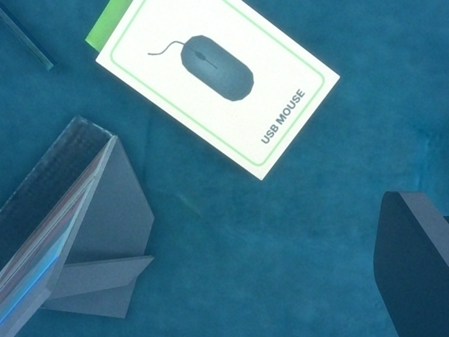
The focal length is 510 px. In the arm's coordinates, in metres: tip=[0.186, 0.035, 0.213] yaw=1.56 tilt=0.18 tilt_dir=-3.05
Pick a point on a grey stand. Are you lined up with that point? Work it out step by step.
Grey stand: at (69, 267)
Spot straight below the gripper: (214, 100)
Error right in the image: about -0.086 m
Error up in the image: about -0.095 m
Image right, in the arm's axes = (cos(yaw), sin(yaw)) = (cos(1.56), sin(1.56)) = (0.011, 1.000)
Image up, in the arm's axes = (-sin(yaw), cos(yaw)) = (-1.000, 0.011)
Move = error right * image right + error up * image up = -0.086 * (0.011, 1.000) + (-0.095) * (-1.000, 0.011) = (0.094, -0.087) m
New position = tip + move = (0.186, 0.035) + (0.094, -0.087) = (0.280, -0.052) m
Length of the move = sqrt(0.094^2 + (-0.087)^2) = 0.128 m
Lined up (within 0.02 m)? 0.128 >= 0.02, so no
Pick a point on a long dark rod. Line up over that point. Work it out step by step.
Long dark rod: at (23, 36)
Spot straight below the gripper: (214, 100)
Error right in the image: about -0.121 m
Error up in the image: about 0.039 m
Image right, in the arm's axes = (cos(yaw), sin(yaw)) = (cos(1.56), sin(1.56)) = (0.011, 1.000)
Image up, in the arm's axes = (-sin(yaw), cos(yaw)) = (-1.000, 0.011)
Move = error right * image right + error up * image up = -0.121 * (0.011, 1.000) + 0.039 * (-1.000, 0.011) = (-0.040, -0.121) m
New position = tip + move = (0.186, 0.035) + (-0.040, -0.121) = (0.146, -0.086) m
Length of the move = sqrt((-0.040)^2 + (-0.121)^2) = 0.127 m
Lined up before the move (within 0.02 m)? 0.127 >= 0.02, so no
